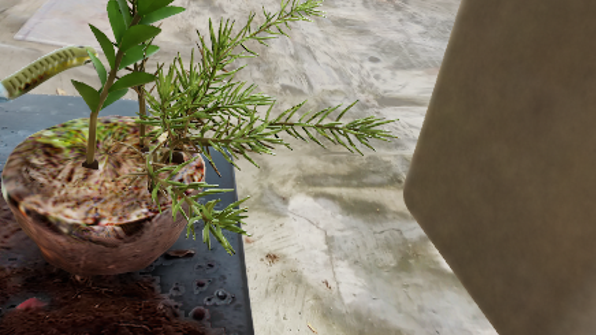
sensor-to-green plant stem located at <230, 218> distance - 9.9 inches
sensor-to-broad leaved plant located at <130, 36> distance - 13.3 inches
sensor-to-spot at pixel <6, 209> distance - 17.3 inches
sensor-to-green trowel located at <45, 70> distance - 21.8 inches
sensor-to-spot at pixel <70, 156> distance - 14.7 inches
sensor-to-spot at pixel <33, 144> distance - 15.0 inches
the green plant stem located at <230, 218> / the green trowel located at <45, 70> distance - 15.9 inches
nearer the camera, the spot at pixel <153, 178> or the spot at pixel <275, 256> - the spot at pixel <153, 178>
